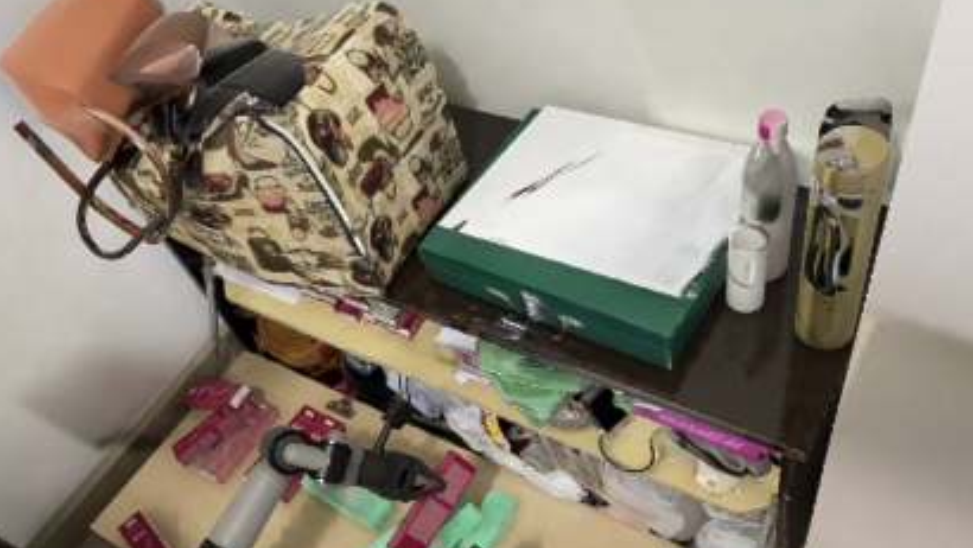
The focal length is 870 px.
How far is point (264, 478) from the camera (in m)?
1.165
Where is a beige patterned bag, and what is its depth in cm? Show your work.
Location: (366, 115)
Endpoints: (242, 270), (369, 0)
Size in pixels = √((369 − 242)² + (270 − 0)²) = 298 px
Actual size ≈ 40.0 cm
Depth = focal length × actual size / size in pixels = 870 × 40.0 / 298 = 116.8 cm
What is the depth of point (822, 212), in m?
0.835
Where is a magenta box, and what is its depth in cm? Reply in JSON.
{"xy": [406, 534], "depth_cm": 127.8}
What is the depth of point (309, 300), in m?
1.560
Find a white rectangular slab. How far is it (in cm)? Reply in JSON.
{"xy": [594, 217], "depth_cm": 112.7}
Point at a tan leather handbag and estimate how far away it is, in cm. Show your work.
Location: (145, 55)
Endpoints: (76, 144), (211, 26)
Size in pixels = √((211 − 76)² + (144 − 26)²) = 179 px
Actual size ≈ 21.4 cm
Depth = focal length × actual size / size in pixels = 870 × 21.4 / 179 = 104.0 cm
